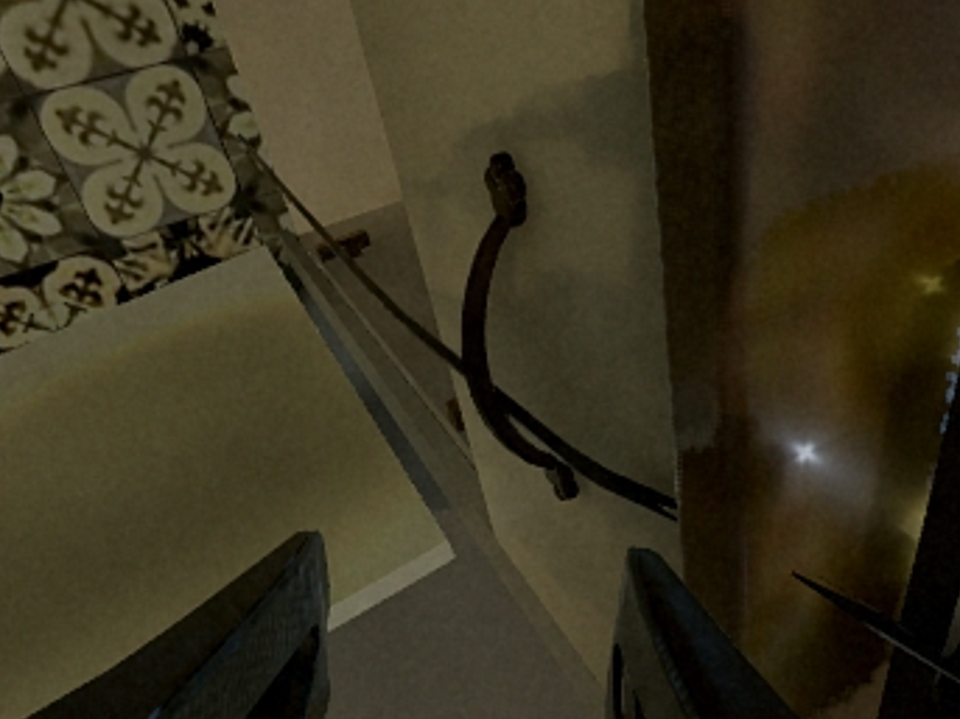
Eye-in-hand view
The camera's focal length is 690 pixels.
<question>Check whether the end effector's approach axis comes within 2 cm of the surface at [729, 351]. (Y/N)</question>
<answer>N</answer>
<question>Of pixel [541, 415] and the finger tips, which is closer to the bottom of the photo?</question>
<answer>the finger tips</answer>
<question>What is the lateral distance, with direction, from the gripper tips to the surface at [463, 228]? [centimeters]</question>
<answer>left 1.7</answer>
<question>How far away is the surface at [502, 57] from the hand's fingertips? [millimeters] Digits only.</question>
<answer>137</answer>
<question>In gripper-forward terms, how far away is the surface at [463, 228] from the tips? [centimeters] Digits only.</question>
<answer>18.2</answer>
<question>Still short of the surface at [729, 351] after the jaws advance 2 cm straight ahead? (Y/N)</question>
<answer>Y</answer>
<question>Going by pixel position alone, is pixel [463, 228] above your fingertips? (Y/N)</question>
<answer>Y</answer>
